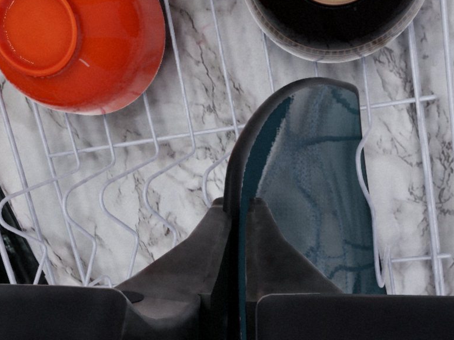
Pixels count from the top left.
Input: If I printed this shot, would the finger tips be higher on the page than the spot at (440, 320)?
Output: Yes.
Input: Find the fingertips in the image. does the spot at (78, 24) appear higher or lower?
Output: The spot at (78, 24) is higher in the image.
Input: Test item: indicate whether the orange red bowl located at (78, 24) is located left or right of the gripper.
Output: Left, I think.
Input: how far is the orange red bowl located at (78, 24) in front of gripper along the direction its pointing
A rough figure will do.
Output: 6 inches forward.
